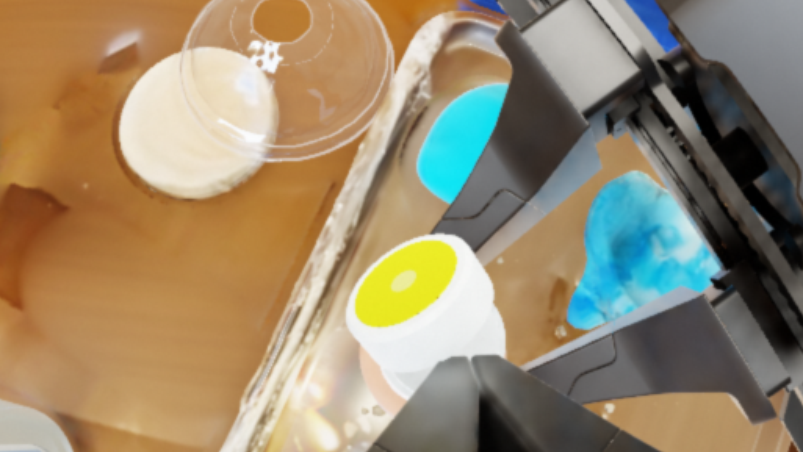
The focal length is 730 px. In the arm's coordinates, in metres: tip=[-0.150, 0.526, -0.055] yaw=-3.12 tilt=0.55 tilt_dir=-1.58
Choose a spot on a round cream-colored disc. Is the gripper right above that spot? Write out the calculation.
Round cream-colored disc: at (151, 135)
Where the gripper would land: (460, 391)
Error right in the image: about -0.110 m
Error up in the image: about 0.113 m
Image right, in the arm's axes = (cos(yaw), sin(yaw)) = (cos(-3.12), sin(-3.12)) = (-1.000, -0.022)
Image up, in the arm's axes = (-sin(yaw), cos(yaw)) = (0.022, -1.000)
Move = error right * image right + error up * image up = -0.110 * (-1.000, -0.022) + 0.113 * (0.022, -1.000) = (0.112, -0.111) m
Target = tip + move = (-0.150, 0.526) + (0.112, -0.111) = (-0.038, 0.415) m
Distance to move = sqrt(0.112^2 + (-0.111)^2) = 0.158 m
Lined up (within 0.02 m)? 0.158 >= 0.02, so no
